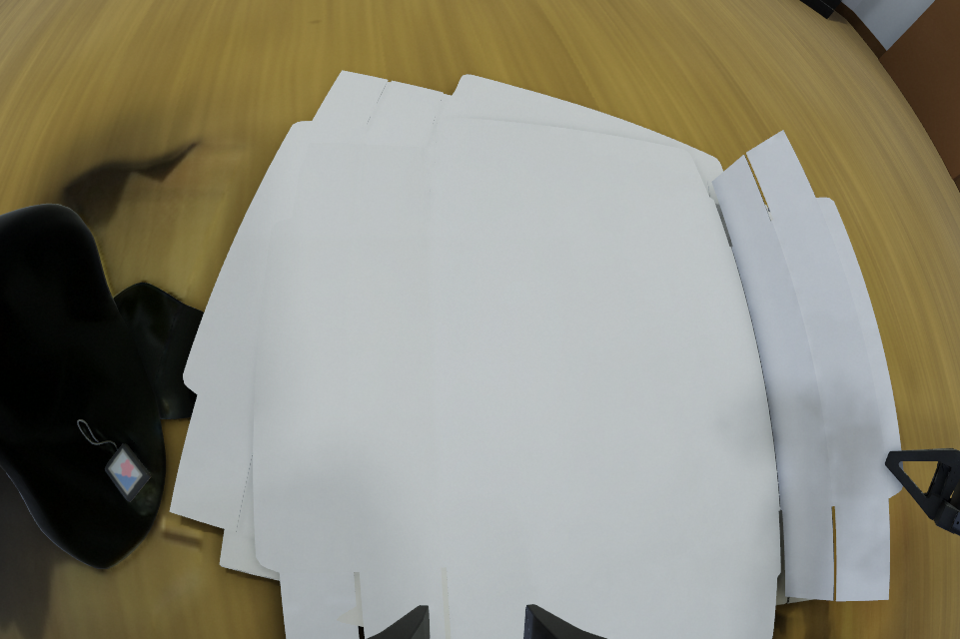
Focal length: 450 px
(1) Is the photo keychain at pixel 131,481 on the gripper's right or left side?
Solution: From the hand's current position, the photo keychain at pixel 131,481 is to the left.
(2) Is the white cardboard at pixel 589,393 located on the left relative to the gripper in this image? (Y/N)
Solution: N
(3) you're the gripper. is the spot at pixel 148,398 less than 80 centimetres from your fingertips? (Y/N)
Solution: Y
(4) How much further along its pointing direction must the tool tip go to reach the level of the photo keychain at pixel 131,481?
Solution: The axial distance from the jaws to the photo keychain at pixel 131,481 is 20 centimetres.
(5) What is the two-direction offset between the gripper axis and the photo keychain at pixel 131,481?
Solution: The sideways and vertical offset from the gripper's axis to the photo keychain at pixel 131,481 is 29 centimetres to the left and 4 centimetres down.
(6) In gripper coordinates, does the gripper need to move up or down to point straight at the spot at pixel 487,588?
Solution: In the gripper's own frame, the vertical direction toward the spot at pixel 487,588 is down.
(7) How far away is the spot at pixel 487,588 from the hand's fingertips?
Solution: The distance separating the spot at pixel 487,588 from the fingertips is 27 centimetres.
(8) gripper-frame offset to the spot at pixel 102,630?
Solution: The hand-frame displacement from the fingertips to the spot at pixel 102,630 is 36 centimetres to the left, 19 centimetres down and 17 centimetres forward.
